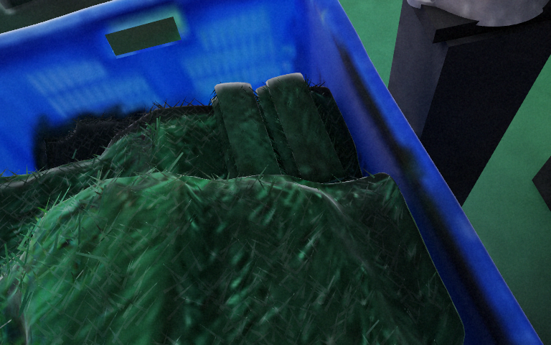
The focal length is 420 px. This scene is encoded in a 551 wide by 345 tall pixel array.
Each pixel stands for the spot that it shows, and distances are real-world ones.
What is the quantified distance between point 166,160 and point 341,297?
0.23 m

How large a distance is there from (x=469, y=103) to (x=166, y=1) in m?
0.42

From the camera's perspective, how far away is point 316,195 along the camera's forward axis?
0.31 metres

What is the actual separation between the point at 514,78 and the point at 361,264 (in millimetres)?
400

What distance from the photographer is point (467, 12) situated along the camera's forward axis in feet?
1.52

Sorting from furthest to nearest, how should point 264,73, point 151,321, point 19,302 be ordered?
point 264,73
point 19,302
point 151,321

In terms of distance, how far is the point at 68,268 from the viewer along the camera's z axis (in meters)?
0.25

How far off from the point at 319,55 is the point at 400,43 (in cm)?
16.0

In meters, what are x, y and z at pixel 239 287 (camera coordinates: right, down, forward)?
(-0.022, 0.070, 0.253)

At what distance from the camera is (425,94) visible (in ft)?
1.87

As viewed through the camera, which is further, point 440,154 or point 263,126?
point 440,154

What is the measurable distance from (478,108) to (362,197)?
0.33m

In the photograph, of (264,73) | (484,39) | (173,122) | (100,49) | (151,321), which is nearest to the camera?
(151,321)

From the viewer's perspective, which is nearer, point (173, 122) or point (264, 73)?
point (173, 122)

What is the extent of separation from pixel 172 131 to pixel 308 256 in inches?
9.03

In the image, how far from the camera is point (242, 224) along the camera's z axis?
0.920 feet

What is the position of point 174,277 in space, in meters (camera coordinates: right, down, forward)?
(-0.058, 0.060, 0.240)

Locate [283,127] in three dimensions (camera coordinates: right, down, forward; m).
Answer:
(0.008, -0.048, 0.444)

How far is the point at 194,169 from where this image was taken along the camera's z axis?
16.26 inches

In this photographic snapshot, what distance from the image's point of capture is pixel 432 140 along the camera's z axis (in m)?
0.63

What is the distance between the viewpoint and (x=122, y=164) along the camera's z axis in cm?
44.3

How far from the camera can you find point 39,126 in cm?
60.3

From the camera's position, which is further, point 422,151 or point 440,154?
point 440,154
